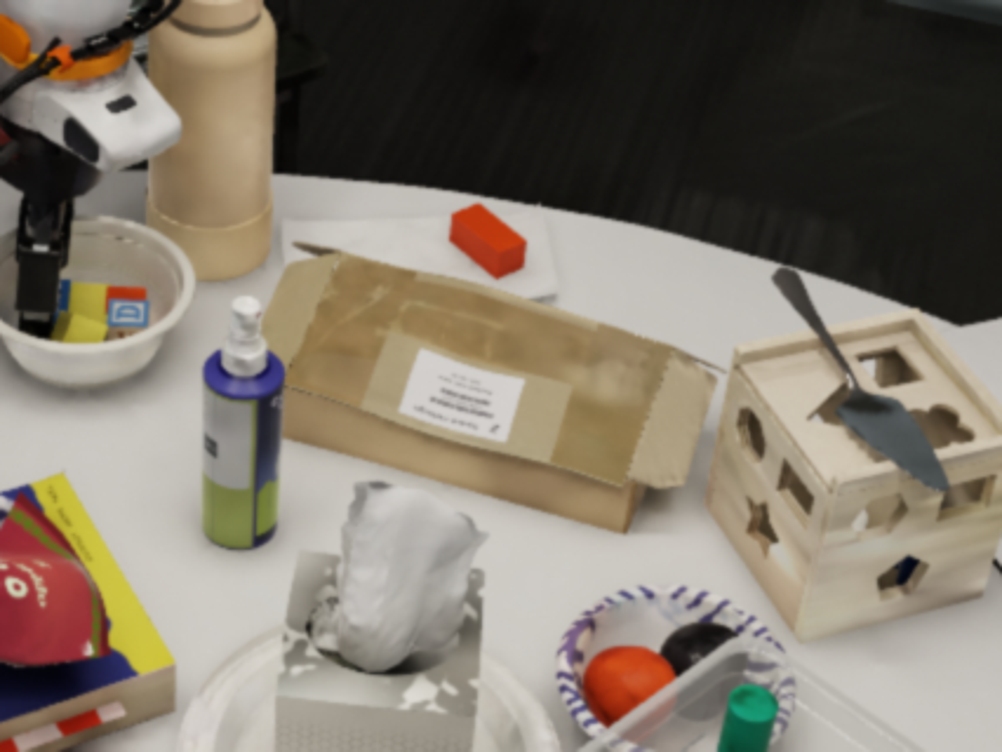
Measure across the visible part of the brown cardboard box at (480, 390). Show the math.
Physical span ≈ 14.1 cm
Opposite edges: (454, 486), (508, 293)
Span in pixels = √((508 - 454)² + (486 - 293)²) = 200 px
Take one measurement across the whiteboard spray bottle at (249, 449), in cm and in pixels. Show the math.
Physical span ≈ 5.0 cm
Opposite edges: (202, 449), (281, 450)
Span in pixels = √((281 - 202)² + (450 - 449)²) = 79 px
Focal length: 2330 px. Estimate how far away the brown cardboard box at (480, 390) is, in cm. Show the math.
Distance from the camera = focal length × physical span / span in pixels = 2330 × 14.1 / 200 = 164.3 cm
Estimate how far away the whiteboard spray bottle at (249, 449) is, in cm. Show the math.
Distance from the camera = focal length × physical span / span in pixels = 2330 × 5.0 / 79 = 147.5 cm
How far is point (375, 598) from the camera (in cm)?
126.0
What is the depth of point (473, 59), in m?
3.474
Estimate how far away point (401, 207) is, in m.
1.842
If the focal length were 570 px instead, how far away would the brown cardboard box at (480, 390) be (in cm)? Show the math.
Distance from the camera = focal length × physical span / span in pixels = 570 × 14.1 / 200 = 40.2 cm
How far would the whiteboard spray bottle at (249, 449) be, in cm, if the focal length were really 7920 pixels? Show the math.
Distance from the camera = focal length × physical span / span in pixels = 7920 × 5.0 / 79 = 501.3 cm
